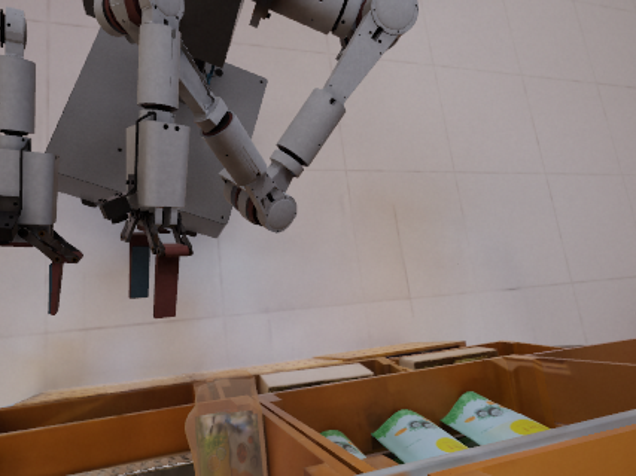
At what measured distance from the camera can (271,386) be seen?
40.80 inches

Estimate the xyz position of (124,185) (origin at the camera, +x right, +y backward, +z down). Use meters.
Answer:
(-0.580, -1.282, -0.158)

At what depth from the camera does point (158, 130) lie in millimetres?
405

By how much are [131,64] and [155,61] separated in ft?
3.673

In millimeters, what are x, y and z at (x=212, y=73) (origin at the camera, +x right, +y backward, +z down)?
(-347, -1415, -537)

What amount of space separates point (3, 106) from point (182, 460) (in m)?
0.462

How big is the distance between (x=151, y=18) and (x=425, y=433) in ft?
2.122

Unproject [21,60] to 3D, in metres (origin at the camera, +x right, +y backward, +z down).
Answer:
(-0.315, -0.451, -0.189)

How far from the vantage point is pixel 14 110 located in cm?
45.3

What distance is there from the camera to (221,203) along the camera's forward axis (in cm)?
137.8

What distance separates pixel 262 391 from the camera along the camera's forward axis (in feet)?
3.506

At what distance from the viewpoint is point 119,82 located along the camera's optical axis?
53.11 inches

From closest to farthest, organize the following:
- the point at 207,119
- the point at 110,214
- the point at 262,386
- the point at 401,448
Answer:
the point at 110,214 → the point at 207,119 → the point at 401,448 → the point at 262,386

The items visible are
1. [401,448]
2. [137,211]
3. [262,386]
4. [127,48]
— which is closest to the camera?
[137,211]

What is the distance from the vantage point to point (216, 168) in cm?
139.9

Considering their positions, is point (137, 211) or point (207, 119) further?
point (207, 119)

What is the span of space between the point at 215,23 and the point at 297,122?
0.813 ft

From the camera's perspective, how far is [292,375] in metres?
1.105

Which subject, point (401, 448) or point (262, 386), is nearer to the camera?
point (401, 448)

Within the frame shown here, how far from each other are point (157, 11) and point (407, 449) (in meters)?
0.634

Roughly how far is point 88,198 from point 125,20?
1104 millimetres

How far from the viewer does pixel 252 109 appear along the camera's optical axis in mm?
1496

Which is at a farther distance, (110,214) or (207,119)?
(207,119)
